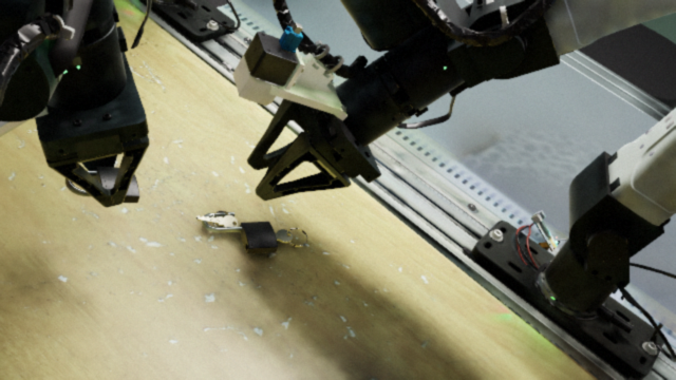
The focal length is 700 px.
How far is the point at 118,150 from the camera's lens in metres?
0.451

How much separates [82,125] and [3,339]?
0.188m

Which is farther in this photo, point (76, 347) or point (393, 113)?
point (393, 113)

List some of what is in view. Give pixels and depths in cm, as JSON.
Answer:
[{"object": "black padlock", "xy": [250, 234], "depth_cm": 63.9}, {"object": "dark grey key", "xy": [227, 222], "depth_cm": 65.3}]

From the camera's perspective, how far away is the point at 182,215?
649 millimetres

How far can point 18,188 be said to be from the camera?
616mm

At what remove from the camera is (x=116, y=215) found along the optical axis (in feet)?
2.055

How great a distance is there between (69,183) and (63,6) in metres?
0.221

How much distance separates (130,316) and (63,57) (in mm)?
272

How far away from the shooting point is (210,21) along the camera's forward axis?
861 millimetres

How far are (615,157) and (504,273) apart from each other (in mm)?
160

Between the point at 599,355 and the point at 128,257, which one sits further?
the point at 599,355

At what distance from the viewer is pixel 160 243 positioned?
0.619 metres

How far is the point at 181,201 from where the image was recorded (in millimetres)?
662

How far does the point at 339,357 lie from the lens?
58.6 cm

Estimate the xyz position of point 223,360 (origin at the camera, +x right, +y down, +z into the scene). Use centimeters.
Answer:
(-9.0, 13.4, 55.3)

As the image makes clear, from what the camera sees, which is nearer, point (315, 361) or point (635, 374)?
point (315, 361)

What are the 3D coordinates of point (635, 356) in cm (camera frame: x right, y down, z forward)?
(28.3, 15.8, 66.7)
